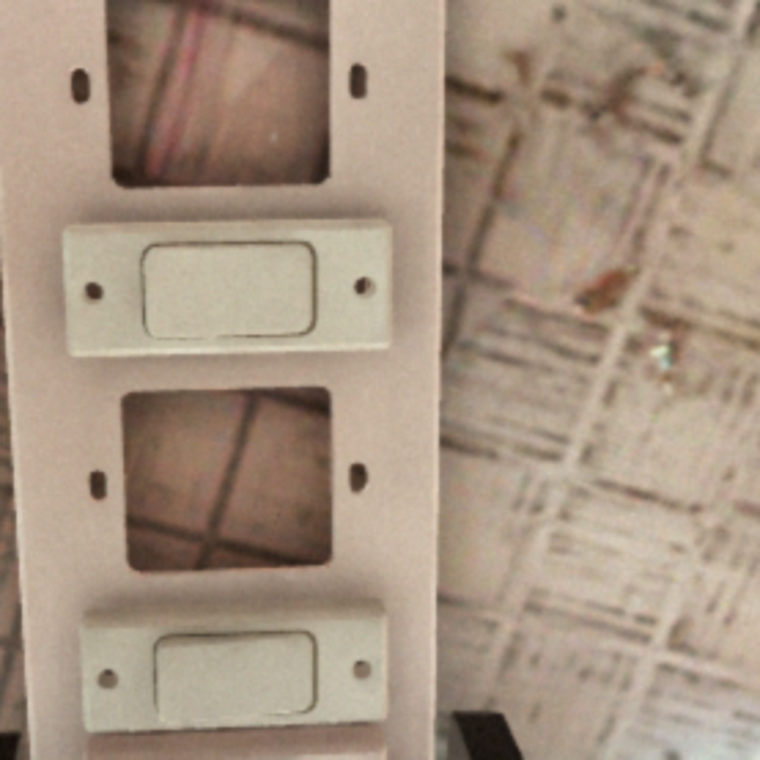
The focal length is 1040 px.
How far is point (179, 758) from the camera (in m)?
0.193
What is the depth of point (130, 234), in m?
0.177
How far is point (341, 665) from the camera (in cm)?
19.2
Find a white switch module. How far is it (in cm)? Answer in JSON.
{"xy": [251, 679], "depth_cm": 19.0}
